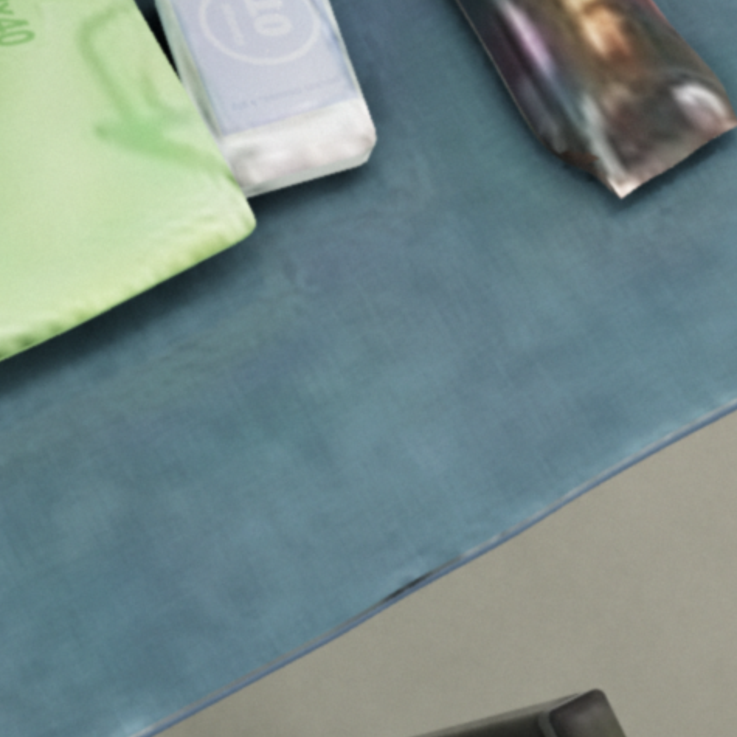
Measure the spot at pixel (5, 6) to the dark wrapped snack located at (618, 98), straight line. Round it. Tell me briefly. Around 19cm, point to point.
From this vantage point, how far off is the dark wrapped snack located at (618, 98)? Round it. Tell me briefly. 56cm, roughly.
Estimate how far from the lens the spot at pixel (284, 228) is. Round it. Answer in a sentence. Its depth is about 55cm.
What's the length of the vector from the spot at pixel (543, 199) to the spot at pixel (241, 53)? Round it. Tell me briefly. Estimated: 11cm.
